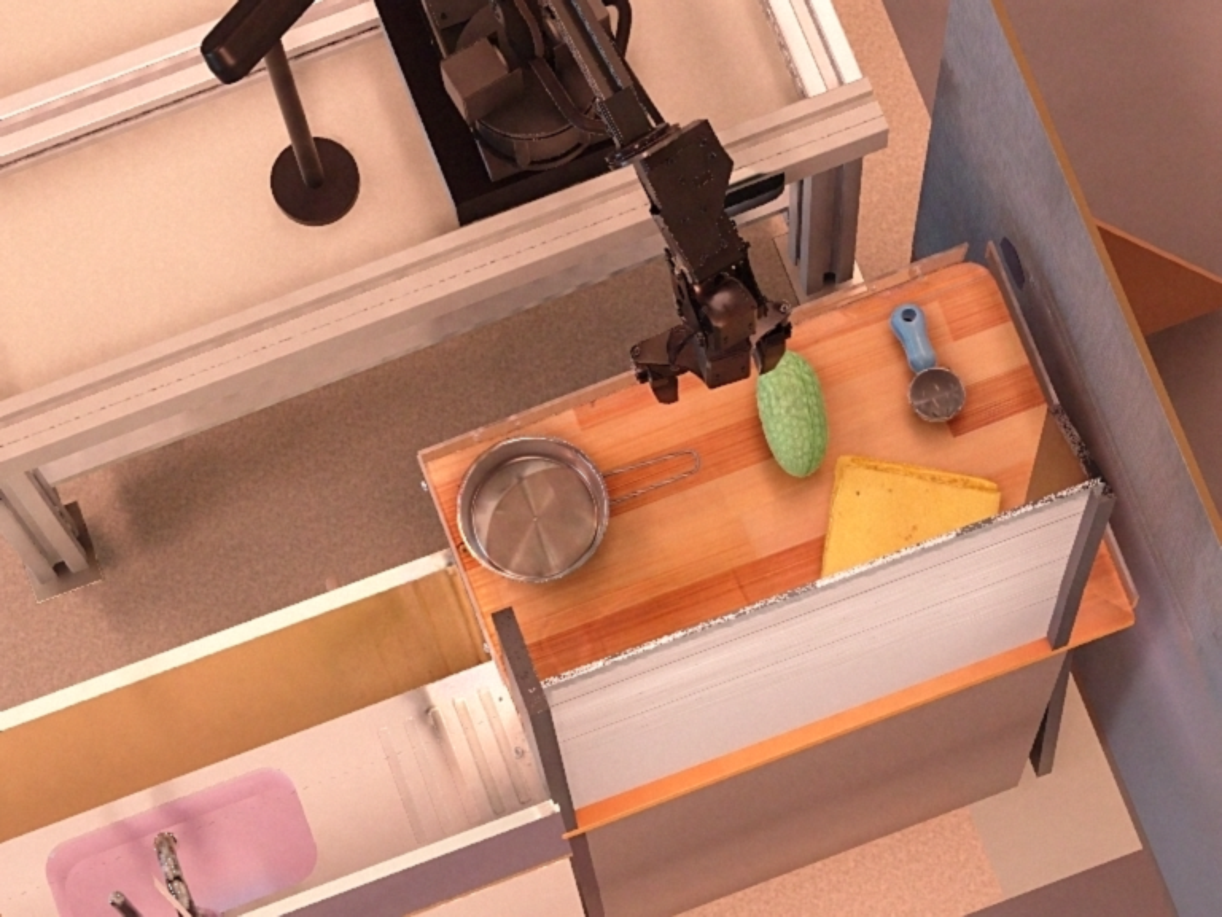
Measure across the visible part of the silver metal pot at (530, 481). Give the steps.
True span ≈ 8.0 cm
Edges: (568, 572), (580, 450)
Apparent span = √((580 − 568)² + (572 − 450)²) = 123 px
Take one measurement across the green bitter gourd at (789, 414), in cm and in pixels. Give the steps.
True span ≈ 4.2 cm
Edges: (762, 423), (825, 404)
Apparent span = √((825 − 762)² + (423 − 404)²) = 66 px
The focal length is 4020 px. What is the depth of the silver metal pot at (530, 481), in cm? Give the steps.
Depth = focal length × true span / apparent span = 4020 × 8.0 / 123 = 261.5 cm
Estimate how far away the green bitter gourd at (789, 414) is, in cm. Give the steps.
Depth = focal length × true span / apparent span = 4020 × 4.2 / 66 = 255.8 cm
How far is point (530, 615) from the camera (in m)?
2.572
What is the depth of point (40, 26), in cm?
273.9
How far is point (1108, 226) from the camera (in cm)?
281.8
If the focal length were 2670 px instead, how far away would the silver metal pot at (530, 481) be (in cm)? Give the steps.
Depth = focal length × true span / apparent span = 2670 × 8.0 / 123 = 173.7 cm
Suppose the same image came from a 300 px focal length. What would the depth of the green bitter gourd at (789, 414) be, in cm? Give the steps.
Depth = focal length × true span / apparent span = 300 × 4.2 / 66 = 19.1 cm
